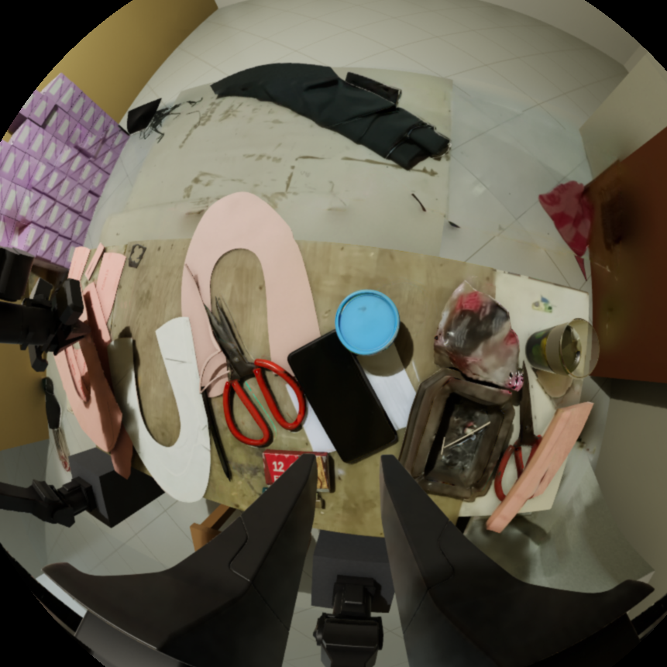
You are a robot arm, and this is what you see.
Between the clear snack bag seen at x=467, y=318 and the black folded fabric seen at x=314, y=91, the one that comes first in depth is the clear snack bag.
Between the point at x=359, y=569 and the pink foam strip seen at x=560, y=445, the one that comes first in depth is the pink foam strip seen at x=560, y=445.
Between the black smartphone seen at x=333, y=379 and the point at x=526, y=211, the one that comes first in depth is the black smartphone seen at x=333, y=379.
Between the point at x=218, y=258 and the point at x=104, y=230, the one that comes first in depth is the point at x=218, y=258.
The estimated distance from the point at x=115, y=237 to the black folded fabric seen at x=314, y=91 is 122.7 centimeters.
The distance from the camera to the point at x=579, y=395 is 30.8 centimeters.
